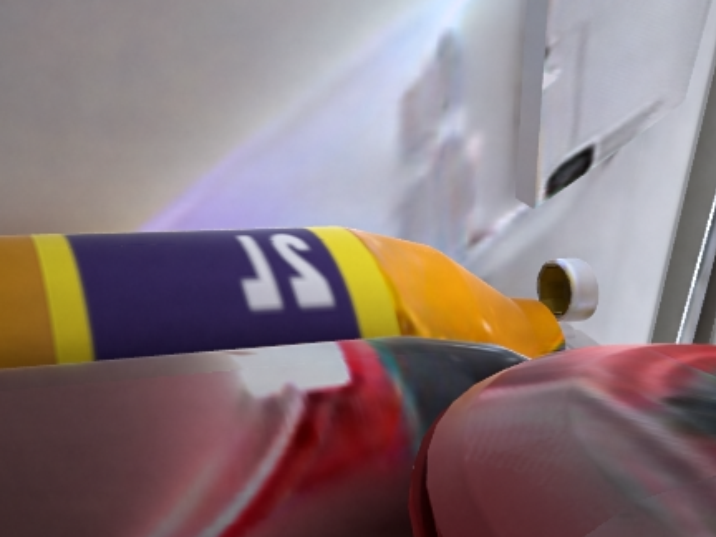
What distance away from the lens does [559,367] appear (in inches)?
10.61

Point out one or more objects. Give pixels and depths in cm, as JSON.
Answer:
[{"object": "soda bottle", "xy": [146, 519], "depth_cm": 27.3}]

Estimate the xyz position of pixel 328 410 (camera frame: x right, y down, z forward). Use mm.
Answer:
(-10, 45, 307)

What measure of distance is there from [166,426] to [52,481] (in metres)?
0.037

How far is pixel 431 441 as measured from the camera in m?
0.253

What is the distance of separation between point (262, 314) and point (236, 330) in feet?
0.041

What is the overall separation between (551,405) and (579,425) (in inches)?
0.54

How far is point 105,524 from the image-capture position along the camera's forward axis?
0.268 metres

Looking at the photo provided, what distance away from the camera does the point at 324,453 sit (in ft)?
0.980

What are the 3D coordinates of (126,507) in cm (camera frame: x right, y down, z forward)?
(-6.7, 6.9, 27.1)

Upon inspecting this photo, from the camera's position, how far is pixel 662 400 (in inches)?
9.55

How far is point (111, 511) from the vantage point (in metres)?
0.269

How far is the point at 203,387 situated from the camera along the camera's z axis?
0.983 ft

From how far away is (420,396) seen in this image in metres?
0.321
